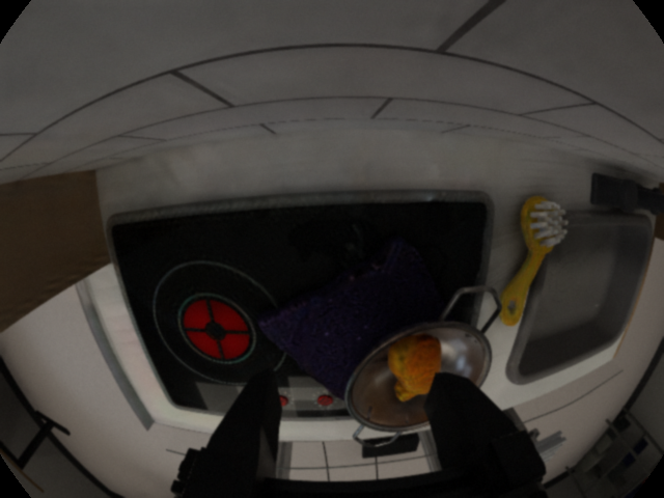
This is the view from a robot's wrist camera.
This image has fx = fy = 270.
From where the picture was taken, the spot at pixel 446,416 is about 0.067 m away.
A straight line from the yellow utensil at 537,222 to the spot at pixel 171,312 would be 0.269 m long.
Depth comparison of the orange-yellow toy at 405,355 and the spot at pixel 159,249: the farther is the spot at pixel 159,249.
A straight line from the spot at pixel 446,416 to the orange-yellow toy at 405,355 would be 0.062 m long.
From where the picture was taken, the yellow utensil at 537,222 is about 0.147 m away.
Going straight from the spot at pixel 135,280 to the spot at pixel 354,185 covers 0.170 m.
The distance between the lens and the spot at pixel 467,312 is 0.175 m.
The spot at pixel 171,312 has a depth from the camera of 0.170 m.
